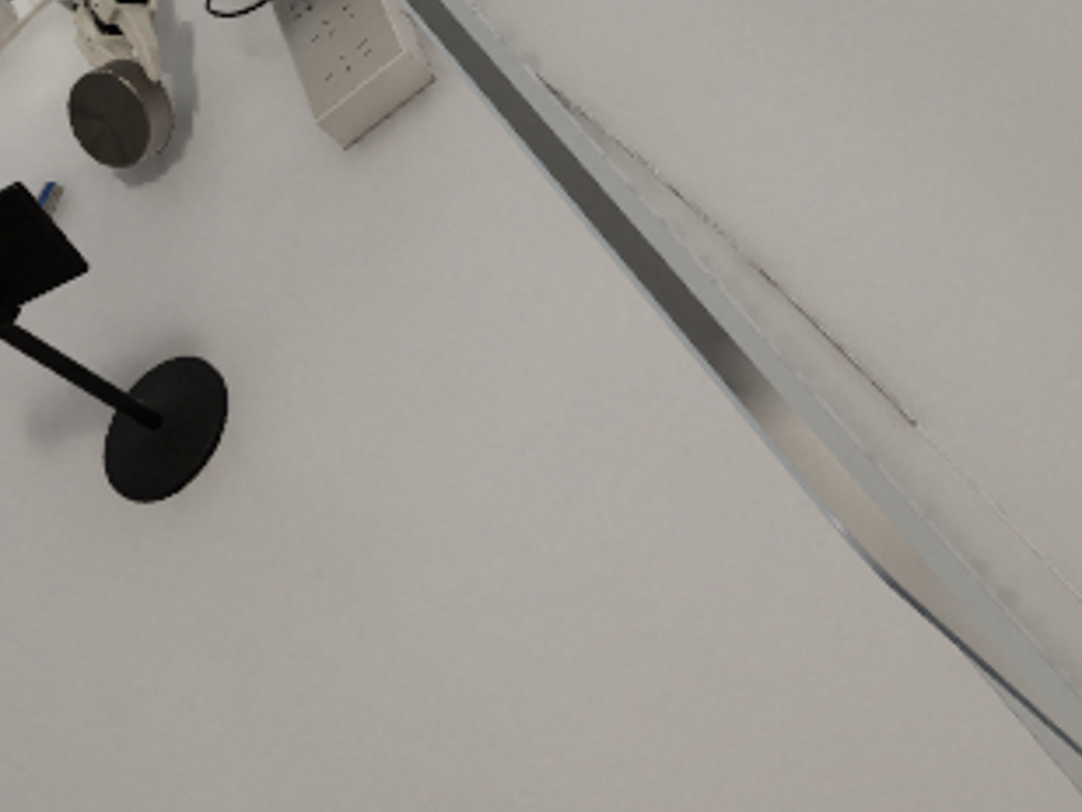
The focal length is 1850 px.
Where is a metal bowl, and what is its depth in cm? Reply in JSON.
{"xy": [127, 103], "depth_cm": 138.1}
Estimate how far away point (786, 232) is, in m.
1.039
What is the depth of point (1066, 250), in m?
0.928
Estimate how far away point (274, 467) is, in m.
1.202
